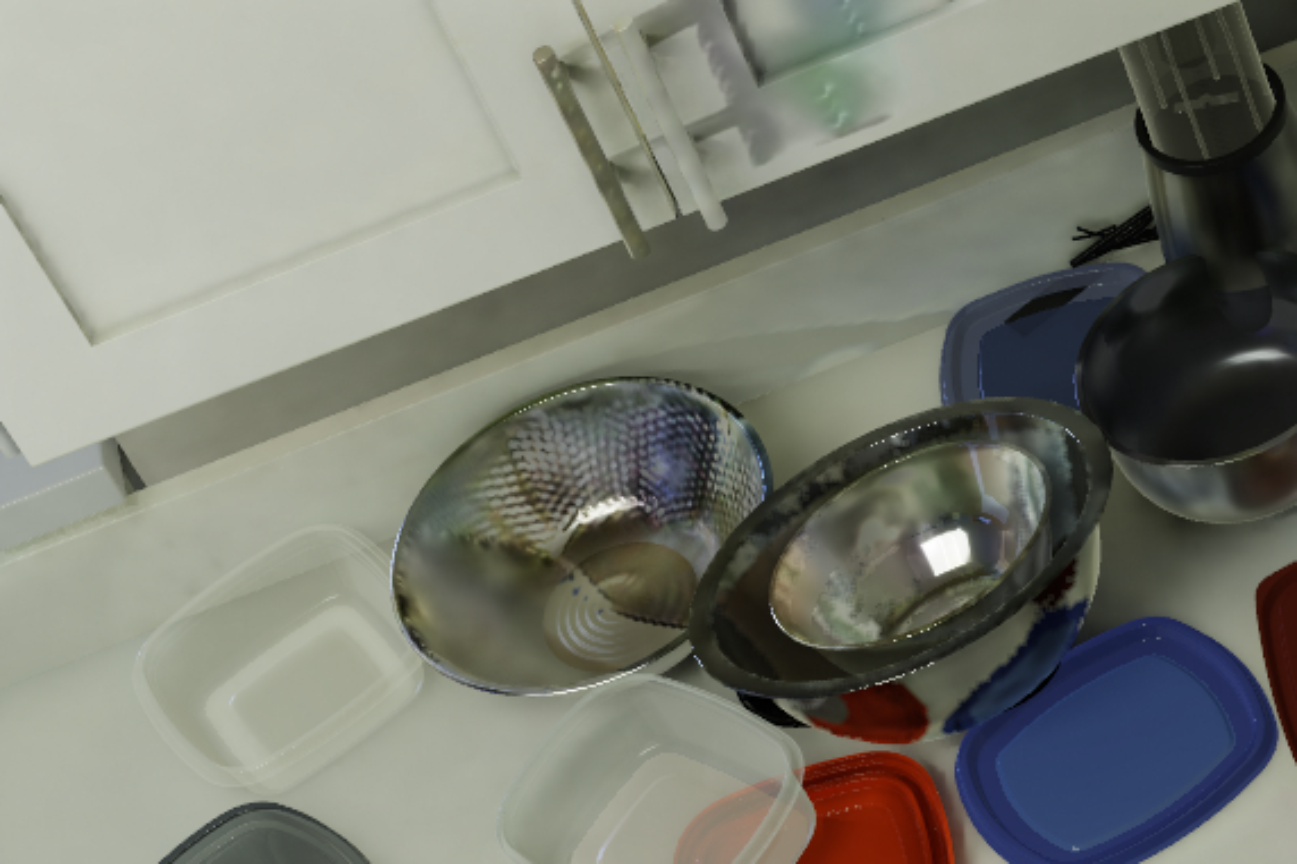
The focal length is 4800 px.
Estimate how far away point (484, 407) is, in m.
3.19
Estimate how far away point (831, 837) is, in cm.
297.1
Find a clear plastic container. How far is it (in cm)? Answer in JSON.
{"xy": [277, 679], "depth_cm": 321.2}
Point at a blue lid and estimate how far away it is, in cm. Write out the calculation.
Pixel: (1087, 781)
Opposite edges: (994, 850), (1236, 657)
Apparent size = sqrt((1236 - 994)**2 + (850 - 657)**2) = 310 px
True size ~ 19.1 cm
Distance = focal length * true size / apparent size = 4800 * 19.1 / 310 = 295.7 cm
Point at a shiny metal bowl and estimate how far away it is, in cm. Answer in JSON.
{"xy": [592, 477], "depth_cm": 319.5}
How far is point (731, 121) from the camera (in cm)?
264.1
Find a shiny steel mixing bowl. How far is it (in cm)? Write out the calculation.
Pixel: (1078, 452)
Opposite edges: (716, 681), (1111, 484)
Apparent size = sqrt((1111 - 716)**2 + (681 - 484)**2) = 441 px
True size ~ 26.6 cm
Distance = focal length * true size / apparent size = 4800 * 26.6 / 441 = 289.5 cm
